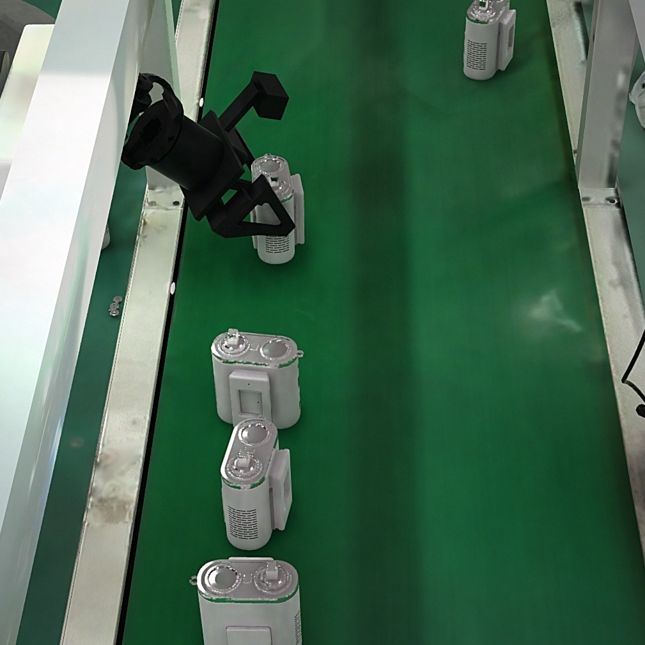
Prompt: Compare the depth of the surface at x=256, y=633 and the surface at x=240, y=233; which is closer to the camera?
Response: The surface at x=256, y=633

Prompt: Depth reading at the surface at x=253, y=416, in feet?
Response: 4.2 ft

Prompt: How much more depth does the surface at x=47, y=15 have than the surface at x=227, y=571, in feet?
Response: 0.8 ft

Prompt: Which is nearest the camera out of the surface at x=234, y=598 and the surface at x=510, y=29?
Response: The surface at x=234, y=598

